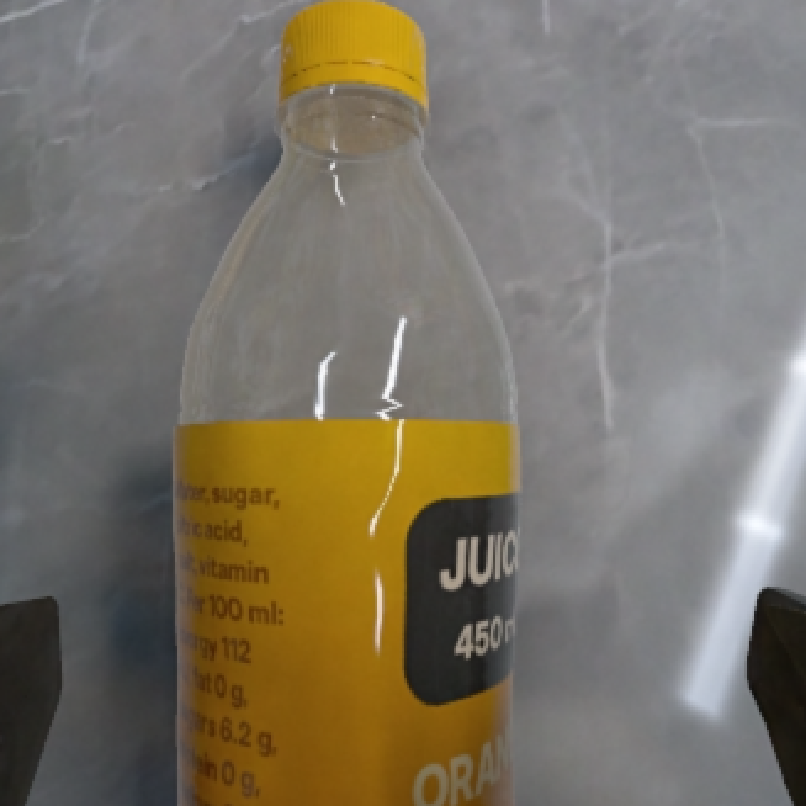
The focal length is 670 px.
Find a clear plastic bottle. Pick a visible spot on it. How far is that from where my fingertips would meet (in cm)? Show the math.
Where the fingertips would meet: at (401, 643), depth ≈ 8.5 cm
Clear plastic bottle: at (346, 272), depth ≈ 10.0 cm
Ahead = object depth - fingertip depth = 10.0 - 8.5 = 1.5 cm
Right of the fingertips ≈ -0.8 cm
Down from the fingertips ≈ -4.8 cm
Total distance = √(ahead² + right² + down²) = √(1.5² + (-0.8)² + (-4.8)²) = 5.1 cm
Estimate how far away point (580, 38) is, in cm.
17.0
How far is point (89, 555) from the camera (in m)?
0.150
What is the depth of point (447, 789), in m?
0.089
